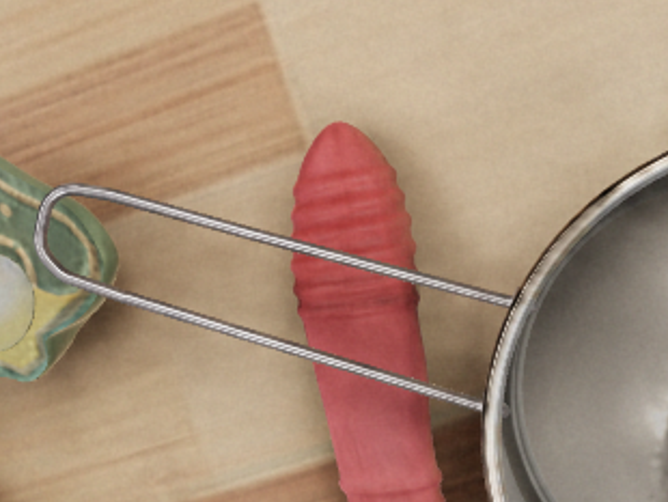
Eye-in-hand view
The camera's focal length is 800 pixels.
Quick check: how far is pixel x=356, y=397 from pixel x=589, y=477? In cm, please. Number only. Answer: 4.8
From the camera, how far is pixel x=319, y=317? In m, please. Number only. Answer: 0.141
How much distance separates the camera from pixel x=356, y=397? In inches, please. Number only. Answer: 5.6
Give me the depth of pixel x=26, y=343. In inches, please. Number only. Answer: 5.4
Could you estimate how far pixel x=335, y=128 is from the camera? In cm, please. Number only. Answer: 14.6
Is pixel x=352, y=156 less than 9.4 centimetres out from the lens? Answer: no
